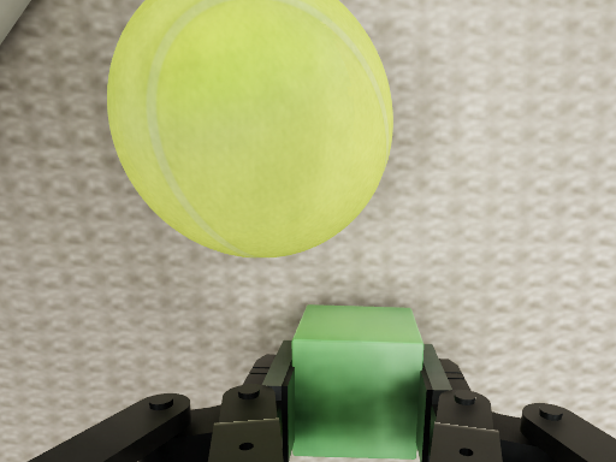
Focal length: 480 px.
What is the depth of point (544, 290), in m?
0.17
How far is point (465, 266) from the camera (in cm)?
16.4
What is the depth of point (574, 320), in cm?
16.9
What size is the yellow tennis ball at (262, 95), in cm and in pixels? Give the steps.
Actual size ≈ 5.9 cm
Opposite edges: (151, 208), (348, 10)
Apparent size = √((348 − 151)² + (208 − 10)²) = 279 px
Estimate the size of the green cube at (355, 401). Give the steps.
Actual size ≈ 4.7 cm
Opposite edges: (354, 458), (359, 306)
Apparent size = √((359 − 354)² + (458 − 306)²) = 152 px
